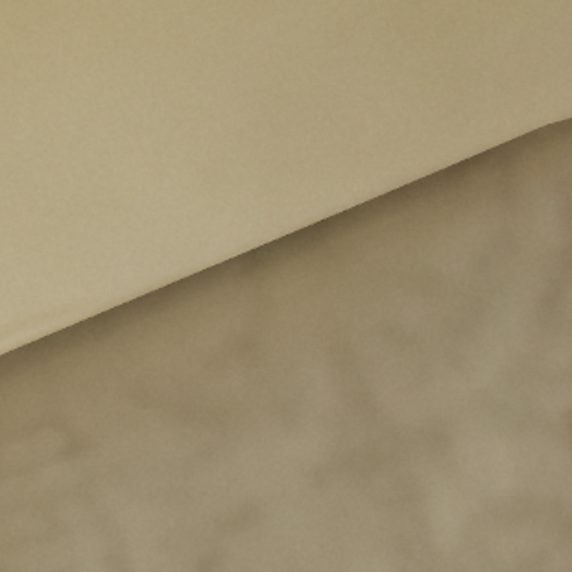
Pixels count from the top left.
Judging from the image, how far is the spot at (292, 178) from the spot at (524, 124)? Measure in inches. 1.7 inches
the spot at (292, 178) further than 5 inches from cam yes
camera to the spot at (524, 124) distance pls
Measure in inches. 10.6 inches
At what distance from the camera does the spot at (475, 135) appear? Measure in inches. 10.6 inches
Need depth of the spot at (176, 78) from the camera. Measure in inches. 10.3 inches
Q: distance between the spot at (176, 78) and the spot at (406, 47)? Measure in inches. 1.6 inches
